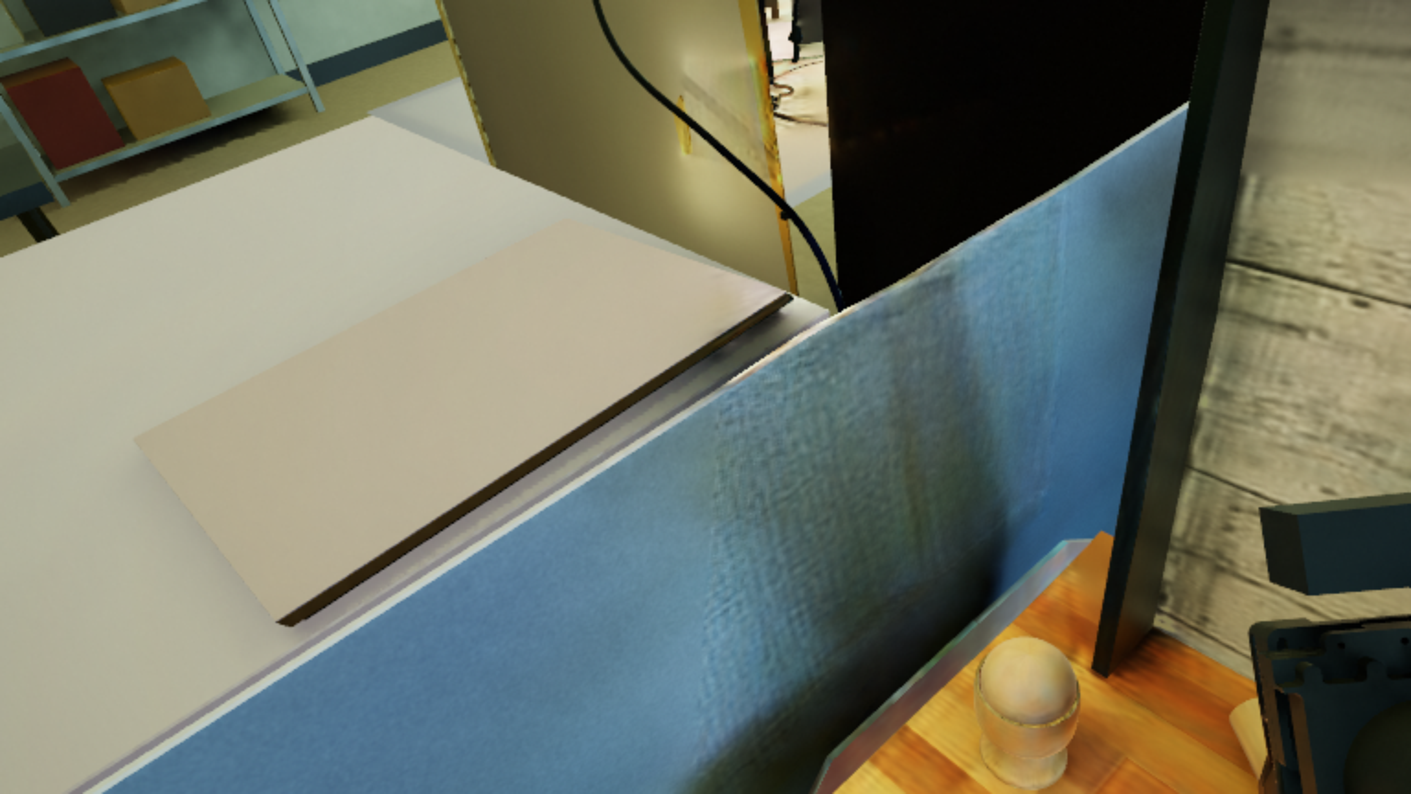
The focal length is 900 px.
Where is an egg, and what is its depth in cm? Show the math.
Location: (1031, 690)
Opposite edges: (981, 680), (1076, 680)
Span in the image = 1076 - 981 = 95 px
Physical span ~ 4.1 cm
Distance = focal length * physical span / span in the image = 900 * 4.1 / 95 = 38.8 cm
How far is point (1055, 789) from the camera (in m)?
0.433
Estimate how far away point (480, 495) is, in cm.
41.1
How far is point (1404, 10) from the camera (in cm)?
27.4
